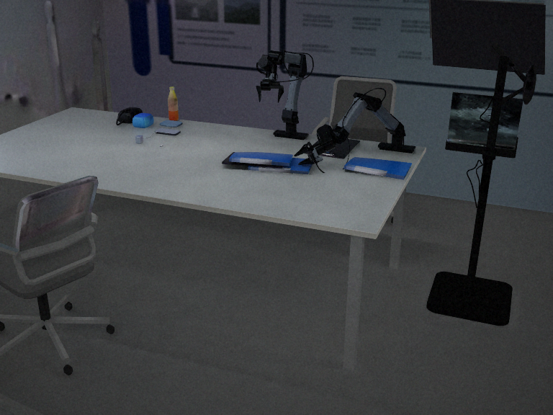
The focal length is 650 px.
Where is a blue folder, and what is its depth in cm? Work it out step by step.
Position in the image: (239, 158)
Edge pixels: (231, 155), (291, 160)
Span in the image = sqrt((291 - 231)^2 + (160 - 155)^2) = 60 px
True span: about 30.9 cm
Distance = focal length * true span / span in the image = 650 * 30.9 / 60 = 334.8 cm
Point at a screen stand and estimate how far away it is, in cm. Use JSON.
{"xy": [487, 24], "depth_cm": 313.3}
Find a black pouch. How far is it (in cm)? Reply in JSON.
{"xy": [124, 117], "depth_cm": 400.9}
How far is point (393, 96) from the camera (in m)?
4.356
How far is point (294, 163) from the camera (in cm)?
335.5
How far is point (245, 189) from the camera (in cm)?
305.7
